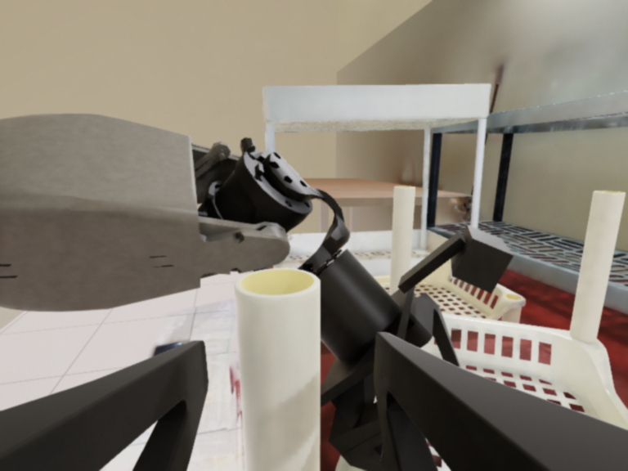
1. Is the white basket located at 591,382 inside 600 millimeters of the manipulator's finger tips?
Yes
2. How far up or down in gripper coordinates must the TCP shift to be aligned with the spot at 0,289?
23 millimeters down
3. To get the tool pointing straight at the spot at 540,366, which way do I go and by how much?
214 millimeters to the right and 146 millimeters down
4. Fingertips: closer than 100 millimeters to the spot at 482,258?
No
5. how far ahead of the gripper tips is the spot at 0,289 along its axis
92 millimeters
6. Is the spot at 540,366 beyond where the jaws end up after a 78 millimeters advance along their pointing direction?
Yes
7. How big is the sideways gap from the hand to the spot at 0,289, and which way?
160 millimeters to the left
